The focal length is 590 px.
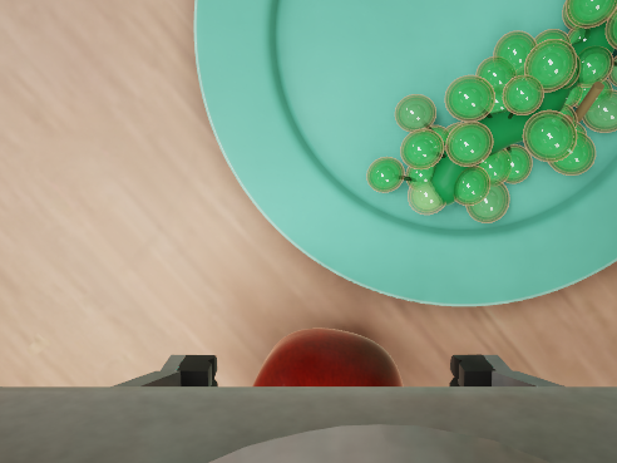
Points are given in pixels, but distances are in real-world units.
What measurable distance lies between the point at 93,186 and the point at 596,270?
0.777 feet

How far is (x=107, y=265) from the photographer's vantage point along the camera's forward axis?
28.3 centimetres

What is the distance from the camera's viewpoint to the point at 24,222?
11.04 inches

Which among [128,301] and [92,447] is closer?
[92,447]

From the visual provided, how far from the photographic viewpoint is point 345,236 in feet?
0.88

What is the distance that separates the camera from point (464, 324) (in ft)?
0.94

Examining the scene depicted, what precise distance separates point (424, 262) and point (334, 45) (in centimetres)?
10.6

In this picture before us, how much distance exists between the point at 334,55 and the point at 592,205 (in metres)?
0.14

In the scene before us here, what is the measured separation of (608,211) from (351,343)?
0.13m

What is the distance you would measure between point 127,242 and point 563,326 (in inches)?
8.50

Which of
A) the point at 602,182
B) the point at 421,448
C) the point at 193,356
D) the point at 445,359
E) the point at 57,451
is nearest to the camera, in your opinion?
the point at 421,448

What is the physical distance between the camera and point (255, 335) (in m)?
0.29

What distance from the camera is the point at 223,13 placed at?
0.833ft

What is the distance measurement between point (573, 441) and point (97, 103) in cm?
23.9

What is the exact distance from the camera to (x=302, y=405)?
0.428 feet

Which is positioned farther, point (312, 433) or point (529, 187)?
point (529, 187)

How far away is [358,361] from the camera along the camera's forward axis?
0.754 ft

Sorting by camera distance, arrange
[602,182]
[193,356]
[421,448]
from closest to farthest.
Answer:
[421,448]
[193,356]
[602,182]

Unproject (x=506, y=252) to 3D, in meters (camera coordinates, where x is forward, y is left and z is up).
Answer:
(0.270, -0.091, -0.010)

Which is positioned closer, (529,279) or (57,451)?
(57,451)

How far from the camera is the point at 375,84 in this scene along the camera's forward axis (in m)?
0.27

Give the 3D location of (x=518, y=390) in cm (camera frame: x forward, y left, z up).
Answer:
(13.9, -5.0, -3.8)

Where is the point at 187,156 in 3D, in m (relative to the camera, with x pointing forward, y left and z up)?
(0.276, 0.057, 0.035)
